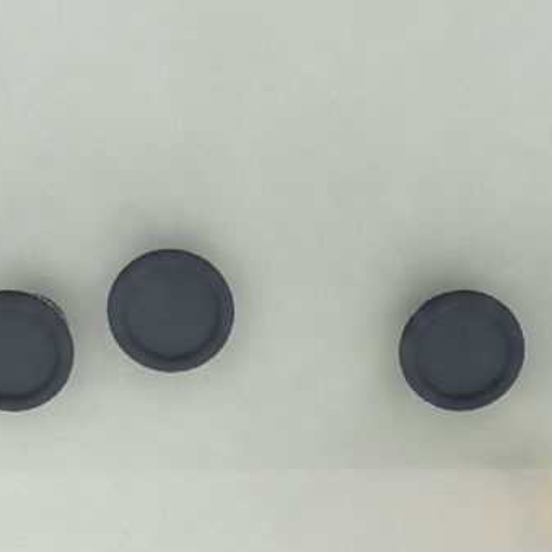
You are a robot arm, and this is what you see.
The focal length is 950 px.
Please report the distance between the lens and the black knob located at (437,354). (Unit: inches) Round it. 7 in
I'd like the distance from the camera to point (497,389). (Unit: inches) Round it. 7 in
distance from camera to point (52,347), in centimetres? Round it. 18 cm
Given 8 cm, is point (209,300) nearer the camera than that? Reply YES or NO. NO
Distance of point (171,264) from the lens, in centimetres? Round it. 18 cm
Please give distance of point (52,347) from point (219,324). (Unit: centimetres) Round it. 3 cm
